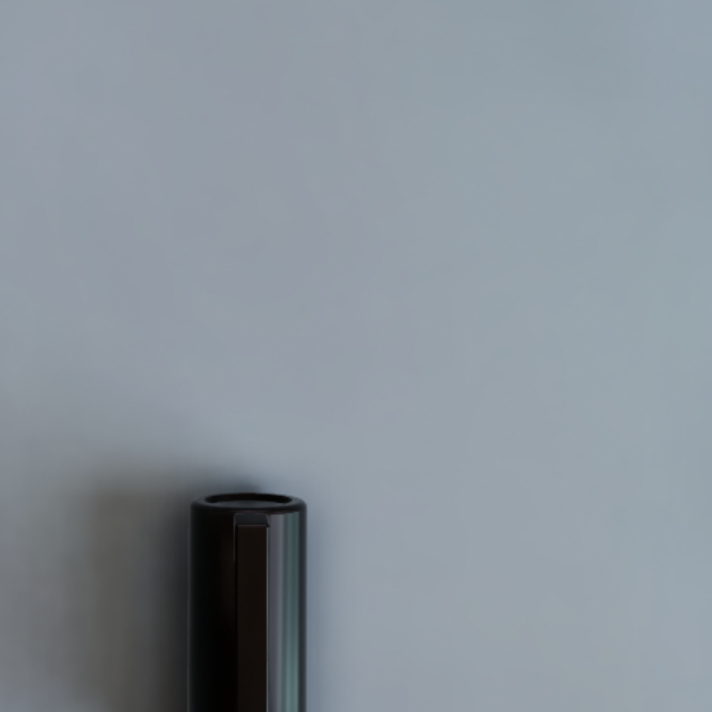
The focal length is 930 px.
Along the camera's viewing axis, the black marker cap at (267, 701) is 11 cm out.
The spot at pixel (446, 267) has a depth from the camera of 14 cm.
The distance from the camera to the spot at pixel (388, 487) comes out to 13 cm.
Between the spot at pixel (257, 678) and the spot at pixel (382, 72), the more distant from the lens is the spot at pixel (382, 72).
